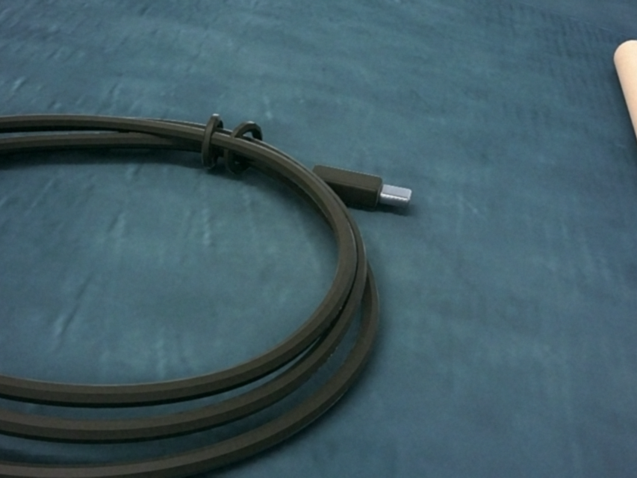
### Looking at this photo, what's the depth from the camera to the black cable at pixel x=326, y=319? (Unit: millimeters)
164 millimeters

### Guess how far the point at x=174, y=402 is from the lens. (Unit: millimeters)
145 millimeters

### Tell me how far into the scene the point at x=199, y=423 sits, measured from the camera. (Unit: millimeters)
143 millimeters

